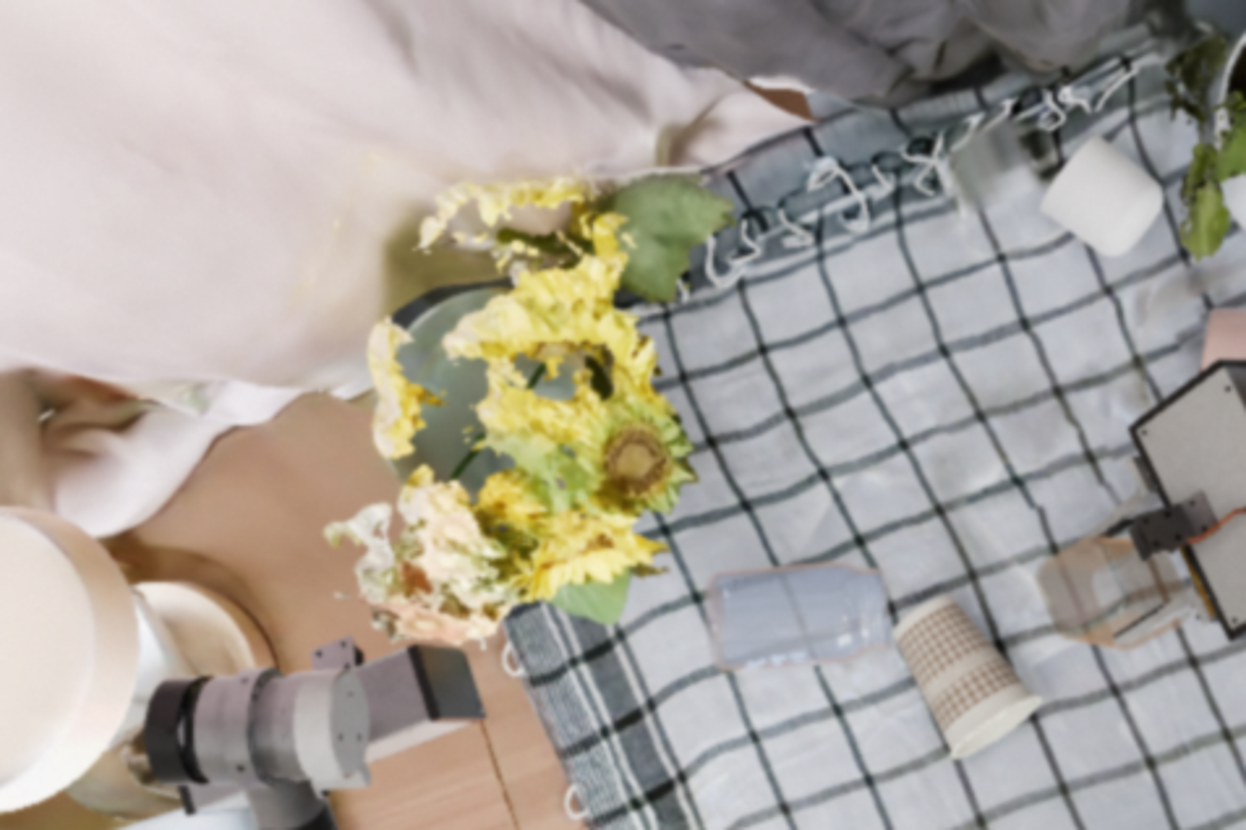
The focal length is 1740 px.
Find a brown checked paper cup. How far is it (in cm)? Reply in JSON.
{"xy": [988, 687], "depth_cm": 117.0}
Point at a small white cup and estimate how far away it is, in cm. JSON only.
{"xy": [1114, 210], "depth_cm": 122.2}
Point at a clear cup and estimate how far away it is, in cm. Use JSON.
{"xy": [771, 599], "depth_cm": 119.2}
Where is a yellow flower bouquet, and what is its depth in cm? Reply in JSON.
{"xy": [468, 562], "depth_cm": 104.0}
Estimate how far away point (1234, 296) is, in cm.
126.4
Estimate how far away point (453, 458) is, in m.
1.24
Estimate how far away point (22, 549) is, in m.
1.02
